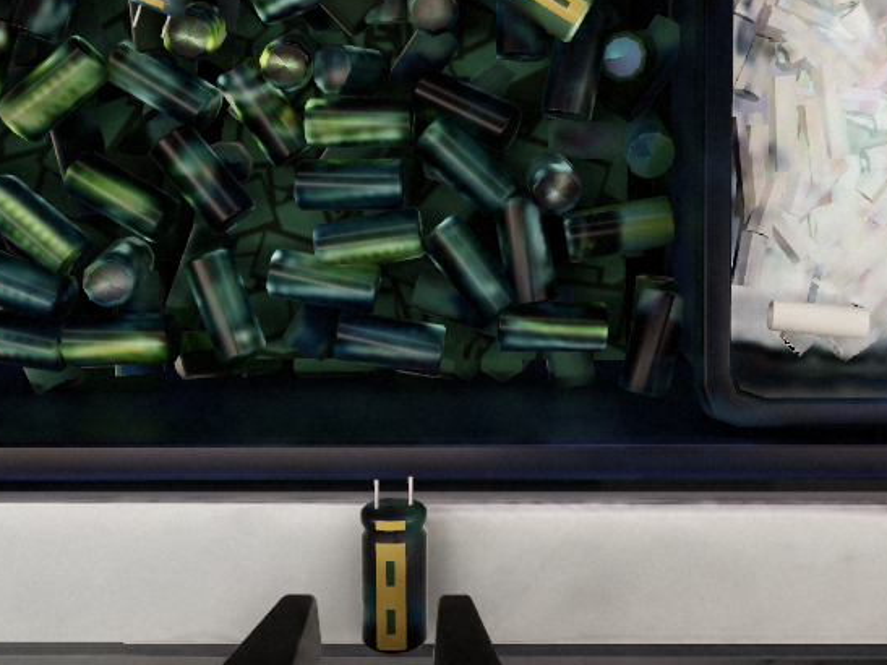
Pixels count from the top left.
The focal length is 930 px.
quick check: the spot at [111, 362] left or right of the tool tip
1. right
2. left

2. left

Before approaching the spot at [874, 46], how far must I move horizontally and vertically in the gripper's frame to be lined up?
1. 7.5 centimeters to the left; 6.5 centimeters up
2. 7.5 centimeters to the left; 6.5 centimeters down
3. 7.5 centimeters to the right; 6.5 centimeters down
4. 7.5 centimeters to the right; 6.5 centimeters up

4. 7.5 centimeters to the right; 6.5 centimeters up

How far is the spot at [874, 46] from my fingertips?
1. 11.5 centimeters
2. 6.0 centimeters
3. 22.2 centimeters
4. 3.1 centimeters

1. 11.5 centimeters

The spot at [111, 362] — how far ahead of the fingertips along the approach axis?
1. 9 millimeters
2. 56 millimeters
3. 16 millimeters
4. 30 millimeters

2. 56 millimeters

